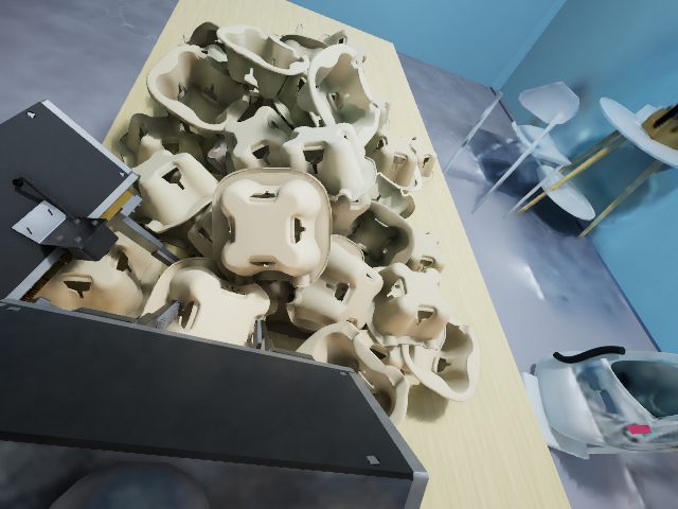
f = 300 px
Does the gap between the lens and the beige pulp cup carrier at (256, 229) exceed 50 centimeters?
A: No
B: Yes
A
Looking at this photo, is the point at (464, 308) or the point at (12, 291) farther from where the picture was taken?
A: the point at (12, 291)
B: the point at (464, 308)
B
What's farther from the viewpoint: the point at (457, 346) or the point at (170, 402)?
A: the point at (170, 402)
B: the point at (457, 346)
B
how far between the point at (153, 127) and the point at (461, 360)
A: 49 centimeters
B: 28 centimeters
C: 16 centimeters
A
